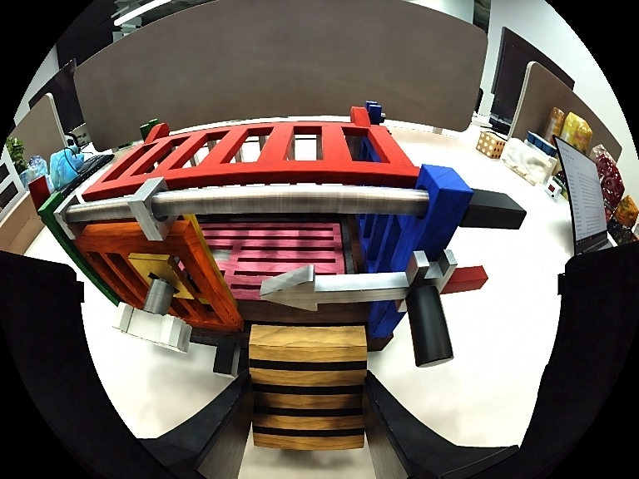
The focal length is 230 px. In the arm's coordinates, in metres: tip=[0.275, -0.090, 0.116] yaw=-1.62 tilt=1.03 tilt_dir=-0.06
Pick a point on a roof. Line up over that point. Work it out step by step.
Roof: at (338, 160)
Where the gripper would land: (309, 388)
Offset right in the image ≈ 0.012 m
Offset up in the image ≈ 0.068 m
Image right, in the arm's axes = (cos(yaw), sin(yaw)) = (cos(-1.62), sin(-1.62)) = (-0.049, -0.999)
Image up, in the arm's axes = (-sin(yaw), cos(yaw)) = (0.999, -0.049)
Move = offset right × image right + offset up × image up = 0.012 × (-0.049, -0.999) + 0.068 × (0.999, -0.049) = (0.067, -0.015) m
New position = tip + move = (0.275, -0.090) + (0.067, -0.015) = (0.342, -0.105) m
Length of the move = √(0.067² + (-0.015)²) = 0.069 m
Lined up to begin with (within 0.02 m)? 0.069 ≥ 0.02, so no
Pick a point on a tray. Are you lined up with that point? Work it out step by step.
Tray: at (349, 265)
Where the gripper would land: (309, 388)
Offset right in the image ≈ 0.030 m
Offset up in the image ≈ 0.091 m
Image right, in the arm's axes = (cos(yaw), sin(yaw)) = (cos(-1.62), sin(-1.62)) = (-0.049, -0.999)
Image up, in the arm's axes = (-sin(yaw), cos(yaw)) = (0.999, -0.049)
Move = offset right × image right + offset up × image up = 0.030 × (-0.049, -0.999) + 0.091 × (0.999, -0.049) = (0.089, -0.034) m
New position = tip + move = (0.275, -0.090) + (0.089, -0.034) = (0.364, -0.124) m
Length of the move = √(0.089² + (-0.034)²) = 0.095 m
Lined up (within 0.02 m)? 0.095 ≥ 0.02, so no
